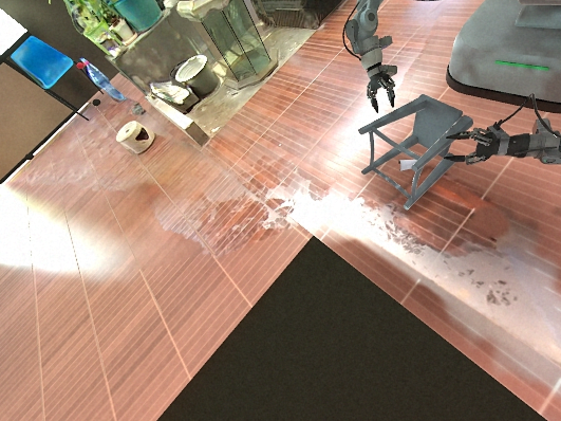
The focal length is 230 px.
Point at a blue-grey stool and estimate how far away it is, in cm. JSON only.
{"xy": [434, 129], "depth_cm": 94.3}
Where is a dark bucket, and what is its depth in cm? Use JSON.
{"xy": [197, 79], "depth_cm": 184.6}
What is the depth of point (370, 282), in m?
0.909
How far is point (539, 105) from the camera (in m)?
0.880
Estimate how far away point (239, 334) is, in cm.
101.3
